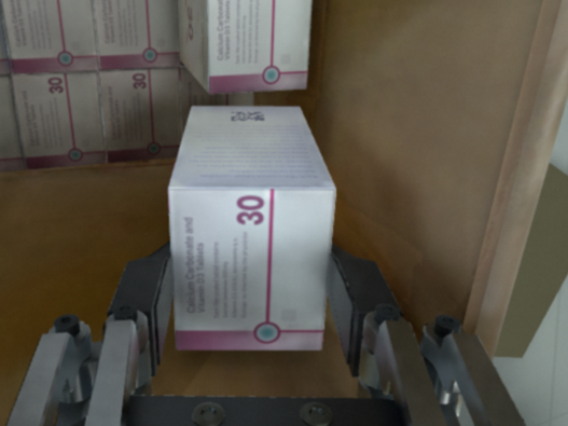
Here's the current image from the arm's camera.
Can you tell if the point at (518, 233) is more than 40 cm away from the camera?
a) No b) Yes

a) No

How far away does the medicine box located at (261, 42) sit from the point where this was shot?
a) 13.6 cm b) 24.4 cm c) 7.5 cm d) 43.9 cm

b) 24.4 cm

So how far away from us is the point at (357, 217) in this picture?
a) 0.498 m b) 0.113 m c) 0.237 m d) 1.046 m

c) 0.237 m

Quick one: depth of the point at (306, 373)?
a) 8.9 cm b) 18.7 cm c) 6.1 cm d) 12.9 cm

b) 18.7 cm

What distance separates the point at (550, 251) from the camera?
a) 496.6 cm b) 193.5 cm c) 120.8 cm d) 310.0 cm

c) 120.8 cm

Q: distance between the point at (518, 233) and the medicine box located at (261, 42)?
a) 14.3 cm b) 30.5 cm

a) 14.3 cm

